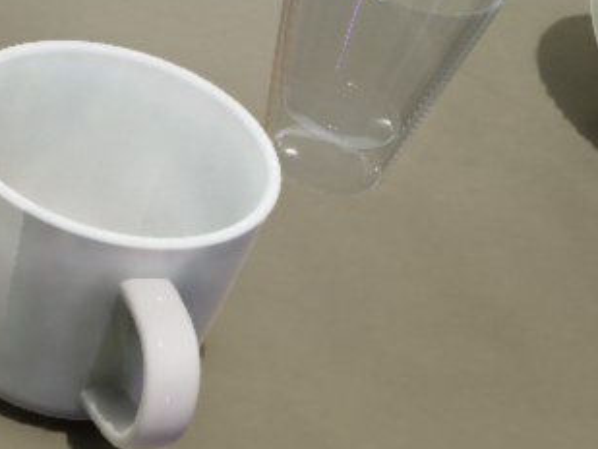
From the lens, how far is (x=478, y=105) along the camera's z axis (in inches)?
24.47

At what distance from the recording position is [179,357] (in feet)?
1.142

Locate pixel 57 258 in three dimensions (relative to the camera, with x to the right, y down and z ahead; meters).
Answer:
(-0.059, 0.008, 0.358)

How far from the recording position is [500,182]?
1.896 feet

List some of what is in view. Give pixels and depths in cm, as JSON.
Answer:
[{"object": "clear glass", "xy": [341, 53], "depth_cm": 48.9}, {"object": "white mug", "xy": [159, 200], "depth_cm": 43.9}]

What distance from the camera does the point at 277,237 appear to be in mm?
504

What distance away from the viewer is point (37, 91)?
416 mm

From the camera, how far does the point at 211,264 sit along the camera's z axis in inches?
14.66

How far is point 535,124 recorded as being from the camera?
24.55 inches

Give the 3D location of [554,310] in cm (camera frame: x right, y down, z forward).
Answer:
(9.0, 3.1, 52.1)

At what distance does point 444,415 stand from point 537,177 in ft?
0.530

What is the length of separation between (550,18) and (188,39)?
0.205 meters

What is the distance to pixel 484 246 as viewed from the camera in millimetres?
539
